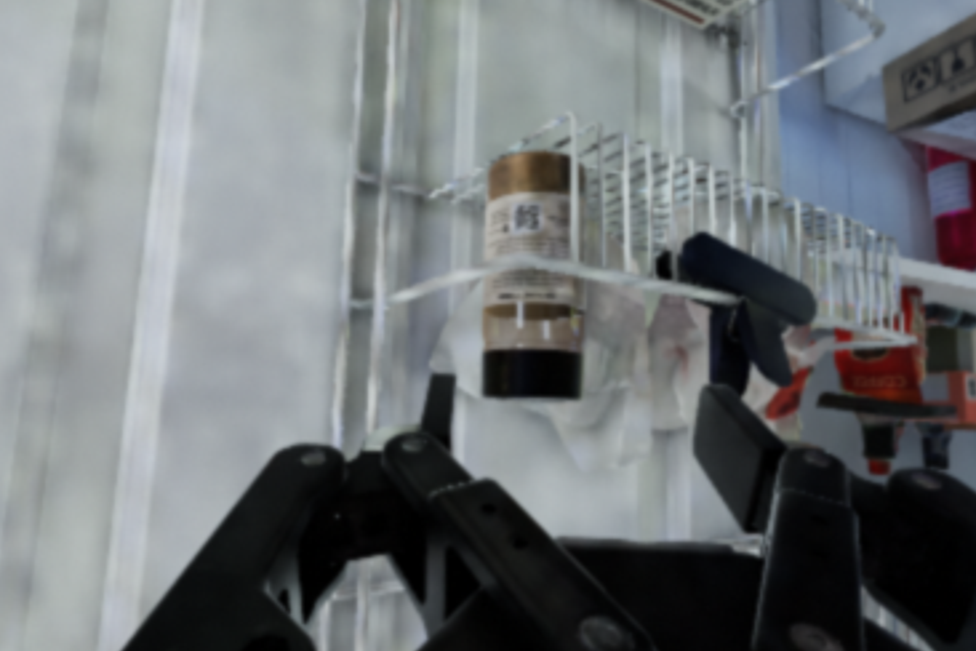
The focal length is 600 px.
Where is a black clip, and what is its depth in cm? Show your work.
Pixel: (734, 348)
Edges: (709, 370), (763, 261)
Apparent size = √((763 - 709)² + (370 - 261)²) = 122 px
Actual size ≈ 5.4 cm
Distance = focal length × actual size / apparent size = 600 × 5.4 / 122 = 26.6 cm
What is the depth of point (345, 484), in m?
0.114
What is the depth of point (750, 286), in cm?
25.4
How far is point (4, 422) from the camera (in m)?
0.217
